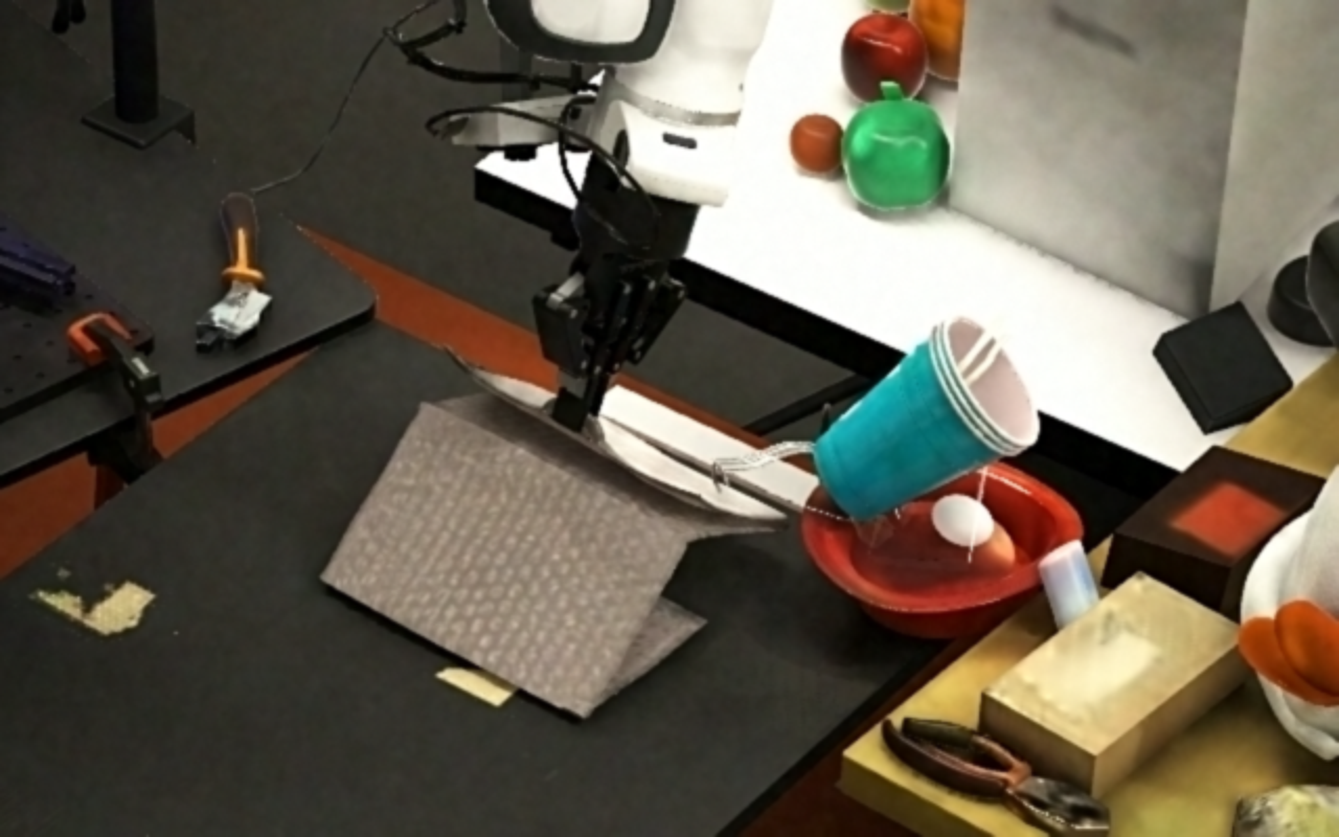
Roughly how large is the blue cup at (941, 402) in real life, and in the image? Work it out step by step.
Actual size ≈ 14.1 cm
Edge pixels: (814, 459), (1018, 369)
Size in pixels = √((1018 - 814)² + (459 - 369)²) = 223 px
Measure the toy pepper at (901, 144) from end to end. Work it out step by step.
Actual size ≈ 8.5 cm
Edge pixels: (863, 202), (928, 105)
Size in pixels = √((928 - 863)² + (202 - 105)²) = 117 px
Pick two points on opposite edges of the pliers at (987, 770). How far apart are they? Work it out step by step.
Actual size ≈ 15.9 cm
Edge pixels: (881, 723), (1110, 826)
Size in pixels = √((1110 - 881)² + (826 - 723)²) = 251 px
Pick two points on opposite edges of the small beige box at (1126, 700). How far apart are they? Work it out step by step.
Actual size ≈ 9.5 cm
Edge pixels: (1066, 626), (1163, 746)
Size in pixels = √((1163 - 1066)² + (746 - 626)²) = 154 px
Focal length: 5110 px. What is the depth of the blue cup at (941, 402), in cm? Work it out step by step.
Distance = focal length × actual size / size in pixels = 5110 × 14.1 / 223 = 323.1 cm
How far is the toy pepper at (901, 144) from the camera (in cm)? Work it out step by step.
Distance = focal length × actual size / size in pixels = 5110 × 8.5 / 117 = 371.2 cm
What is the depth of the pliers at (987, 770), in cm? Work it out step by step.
Distance = focal length × actual size / size in pixels = 5110 × 15.9 / 251 = 323.7 cm
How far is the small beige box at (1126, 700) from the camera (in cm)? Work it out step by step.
Distance = focal length × actual size / size in pixels = 5110 × 9.5 / 154 = 315.2 cm
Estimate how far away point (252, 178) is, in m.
4.893
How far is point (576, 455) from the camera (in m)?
3.222
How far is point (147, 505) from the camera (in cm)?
329.0
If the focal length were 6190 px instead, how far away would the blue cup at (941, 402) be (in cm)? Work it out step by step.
Distance = focal length × actual size / size in pixels = 6190 × 14.1 / 223 = 391.4 cm
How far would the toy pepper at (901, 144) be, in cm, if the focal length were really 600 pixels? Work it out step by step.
Distance = focal length × actual size / size in pixels = 600 × 8.5 / 117 = 43.6 cm
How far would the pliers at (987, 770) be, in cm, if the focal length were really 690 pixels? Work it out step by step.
Distance = focal length × actual size / size in pixels = 690 × 15.9 / 251 = 43.7 cm
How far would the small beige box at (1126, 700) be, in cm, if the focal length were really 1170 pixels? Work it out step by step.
Distance = focal length × actual size / size in pixels = 1170 × 9.5 / 154 = 72.2 cm
